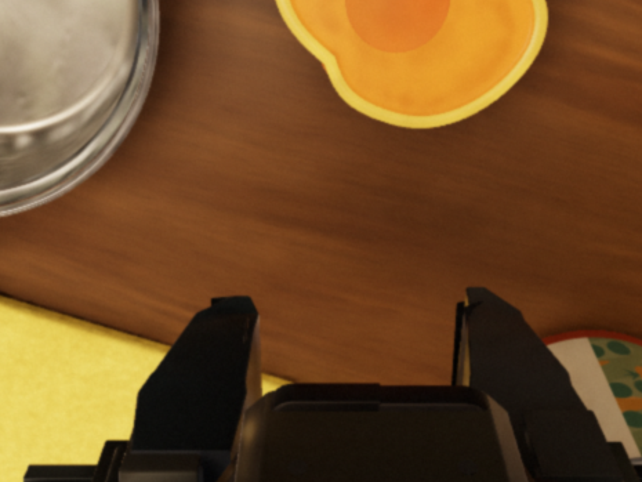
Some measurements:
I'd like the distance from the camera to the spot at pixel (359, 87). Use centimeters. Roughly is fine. 18 centimeters
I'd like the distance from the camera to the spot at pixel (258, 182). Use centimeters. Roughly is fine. 23 centimeters
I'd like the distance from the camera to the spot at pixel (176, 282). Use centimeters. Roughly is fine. 24 centimeters
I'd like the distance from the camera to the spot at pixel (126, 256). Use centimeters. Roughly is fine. 24 centimeters
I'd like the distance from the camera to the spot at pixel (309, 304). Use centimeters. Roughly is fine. 24 centimeters
